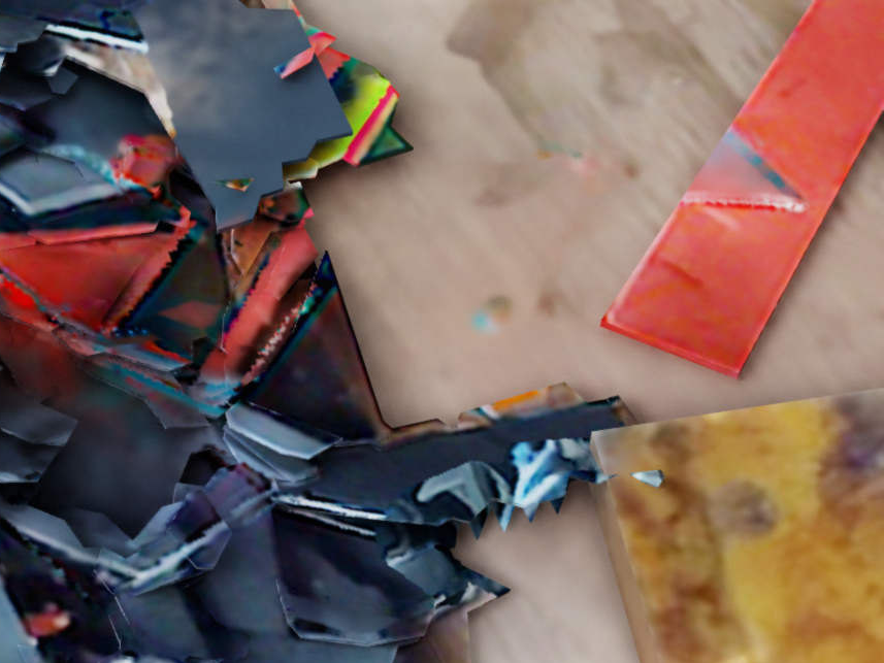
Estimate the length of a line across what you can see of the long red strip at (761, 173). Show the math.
Real size ≈ 2.3 cm
Edge pixels: (714, 148), (828, 210)
Size in the image = √((828 - 714)² + (210 - 148)²) = 130 px
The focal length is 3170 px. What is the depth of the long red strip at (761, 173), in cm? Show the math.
Distance from the camera = focal length · real size / size in the image = 3170 · 2.3 / 130 = 56.1 cm
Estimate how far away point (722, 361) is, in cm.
52.7
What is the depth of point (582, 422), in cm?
51.6
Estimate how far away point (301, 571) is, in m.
0.491
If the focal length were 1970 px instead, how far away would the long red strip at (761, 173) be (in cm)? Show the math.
Distance from the camera = focal length · real size / size in the image = 1970 · 2.3 / 130 = 34.9 cm
